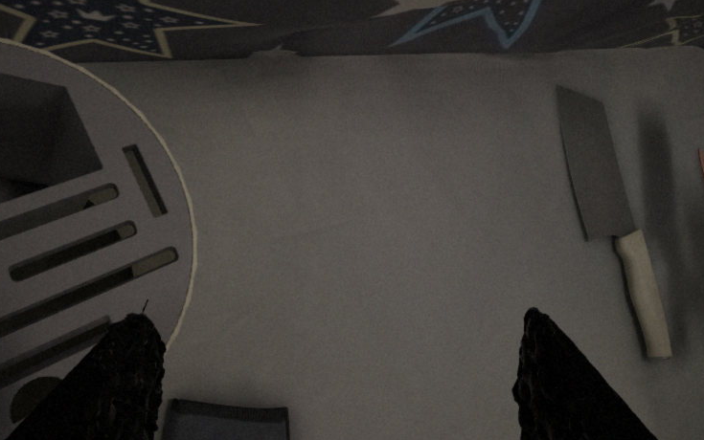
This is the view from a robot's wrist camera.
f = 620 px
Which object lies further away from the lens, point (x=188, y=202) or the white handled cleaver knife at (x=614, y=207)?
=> the white handled cleaver knife at (x=614, y=207)
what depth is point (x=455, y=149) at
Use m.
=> about 0.552 meters
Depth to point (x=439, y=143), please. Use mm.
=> about 545 millimeters
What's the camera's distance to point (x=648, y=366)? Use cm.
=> about 60.5 centimeters
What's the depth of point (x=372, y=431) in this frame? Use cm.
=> about 46.6 centimeters
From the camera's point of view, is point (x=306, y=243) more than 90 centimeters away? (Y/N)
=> N
